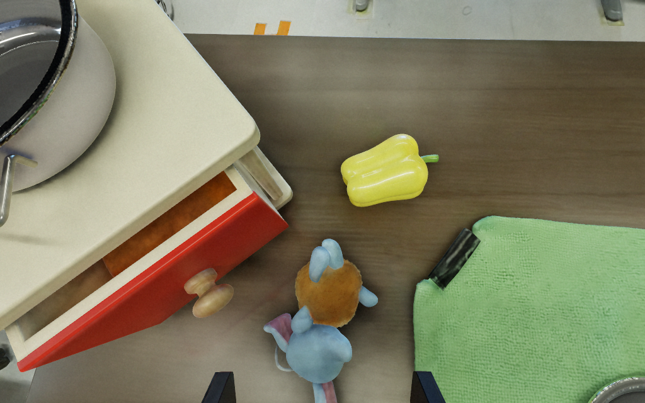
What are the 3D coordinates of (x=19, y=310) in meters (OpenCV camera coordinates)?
(-0.115, 0.042, 0.100)

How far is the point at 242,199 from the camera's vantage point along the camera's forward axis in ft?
0.38

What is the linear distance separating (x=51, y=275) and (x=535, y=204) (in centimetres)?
29.2

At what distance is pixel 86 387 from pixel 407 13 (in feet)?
4.86

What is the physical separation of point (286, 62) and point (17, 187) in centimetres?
21.8

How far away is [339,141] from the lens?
0.23 meters

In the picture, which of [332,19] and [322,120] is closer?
[322,120]

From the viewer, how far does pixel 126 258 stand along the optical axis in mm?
154

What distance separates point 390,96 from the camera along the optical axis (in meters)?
0.24

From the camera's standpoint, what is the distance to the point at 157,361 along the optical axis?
0.19 meters

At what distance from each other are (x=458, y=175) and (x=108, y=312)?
0.24 metres

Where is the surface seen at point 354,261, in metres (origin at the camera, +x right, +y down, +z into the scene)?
(0.024, 0.046, 0.202)

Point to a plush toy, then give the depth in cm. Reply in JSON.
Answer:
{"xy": [303, 340], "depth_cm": 16.2}

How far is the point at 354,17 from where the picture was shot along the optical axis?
1169mm

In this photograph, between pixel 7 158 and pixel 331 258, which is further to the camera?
pixel 331 258

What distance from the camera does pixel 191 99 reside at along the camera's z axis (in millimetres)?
114

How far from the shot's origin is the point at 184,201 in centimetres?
16.1

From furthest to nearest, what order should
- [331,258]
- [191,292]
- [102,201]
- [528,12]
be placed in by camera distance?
[528,12]
[331,258]
[191,292]
[102,201]

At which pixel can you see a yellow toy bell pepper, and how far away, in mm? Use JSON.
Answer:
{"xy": [396, 177], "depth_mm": 175}
